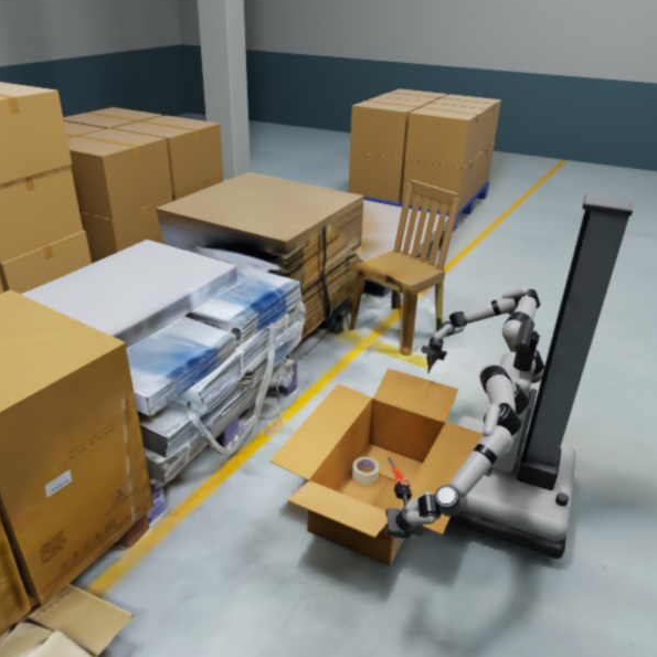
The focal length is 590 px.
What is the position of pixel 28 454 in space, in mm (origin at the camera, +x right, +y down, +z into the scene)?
(-755, 316, 1499)

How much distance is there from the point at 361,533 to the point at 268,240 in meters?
1.39

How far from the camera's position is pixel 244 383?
97.00 inches

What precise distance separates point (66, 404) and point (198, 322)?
79.9 cm

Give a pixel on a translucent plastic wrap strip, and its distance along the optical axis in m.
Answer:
[244,432], 2.460 m

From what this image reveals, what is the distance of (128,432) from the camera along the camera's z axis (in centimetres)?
179.9

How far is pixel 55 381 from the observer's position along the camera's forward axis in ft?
4.93

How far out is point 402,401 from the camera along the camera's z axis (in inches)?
95.13

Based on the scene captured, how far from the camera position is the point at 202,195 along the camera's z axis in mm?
3237

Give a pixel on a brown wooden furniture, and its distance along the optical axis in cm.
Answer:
(409, 282), 305.4 cm

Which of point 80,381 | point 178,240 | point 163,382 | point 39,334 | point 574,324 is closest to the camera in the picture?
point 80,381

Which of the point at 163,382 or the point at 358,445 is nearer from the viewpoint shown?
the point at 163,382

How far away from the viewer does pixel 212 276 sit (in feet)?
8.01

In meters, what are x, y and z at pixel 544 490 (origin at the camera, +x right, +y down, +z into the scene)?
(0.769, 0.577, 2.102)

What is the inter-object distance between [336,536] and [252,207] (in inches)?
68.92

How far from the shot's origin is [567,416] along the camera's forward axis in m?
1.97

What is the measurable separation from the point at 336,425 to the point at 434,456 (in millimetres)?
389

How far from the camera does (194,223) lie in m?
2.96
